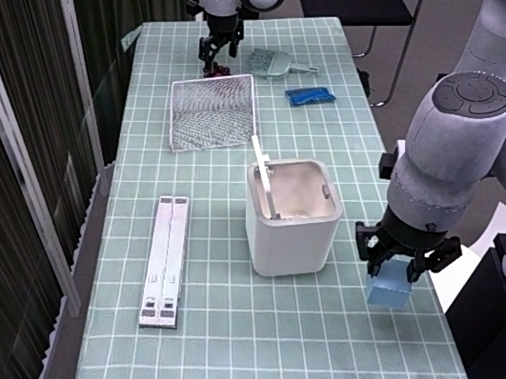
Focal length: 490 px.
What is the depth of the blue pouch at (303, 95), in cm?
122.5
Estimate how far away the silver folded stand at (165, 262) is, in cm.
91.0
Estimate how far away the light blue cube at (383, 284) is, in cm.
72.4
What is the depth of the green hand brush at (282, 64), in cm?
131.3
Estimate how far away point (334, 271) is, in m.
0.895
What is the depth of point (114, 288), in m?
0.879
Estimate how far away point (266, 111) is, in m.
1.221
